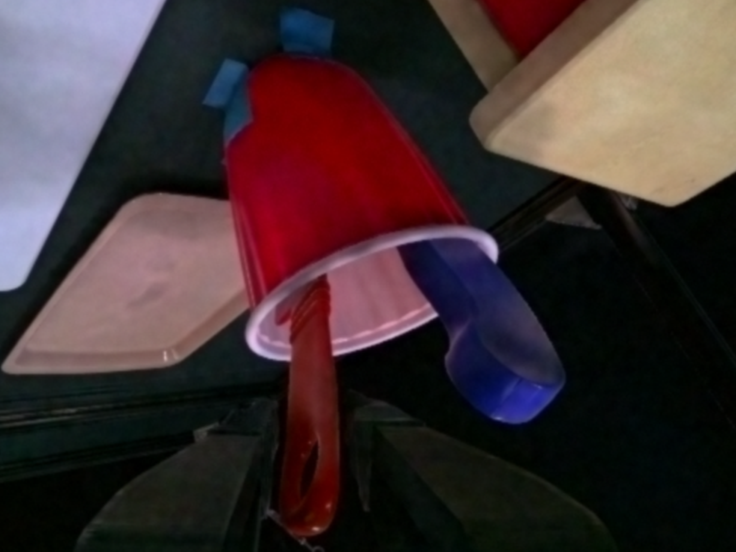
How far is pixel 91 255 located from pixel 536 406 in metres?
0.23

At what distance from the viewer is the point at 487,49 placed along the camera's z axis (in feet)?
0.47

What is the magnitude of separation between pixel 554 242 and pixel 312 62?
31.9 cm

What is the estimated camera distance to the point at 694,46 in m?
0.14

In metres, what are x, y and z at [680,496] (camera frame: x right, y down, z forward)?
(0.218, 0.157, 0.406)

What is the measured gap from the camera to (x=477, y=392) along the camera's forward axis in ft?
0.43

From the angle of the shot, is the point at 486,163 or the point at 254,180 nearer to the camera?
the point at 254,180

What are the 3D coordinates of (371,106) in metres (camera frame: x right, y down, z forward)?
(0.000, -0.064, 0.207)

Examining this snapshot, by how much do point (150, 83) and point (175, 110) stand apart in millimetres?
19

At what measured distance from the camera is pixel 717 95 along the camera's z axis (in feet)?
0.54

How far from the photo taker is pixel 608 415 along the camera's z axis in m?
0.44

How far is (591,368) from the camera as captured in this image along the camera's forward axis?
449 mm

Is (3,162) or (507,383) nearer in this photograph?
(507,383)

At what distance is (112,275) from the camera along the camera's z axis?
312 millimetres

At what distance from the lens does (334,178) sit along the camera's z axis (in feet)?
0.59

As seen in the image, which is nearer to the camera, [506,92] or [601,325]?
[506,92]

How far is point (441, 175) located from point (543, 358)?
0.25 m
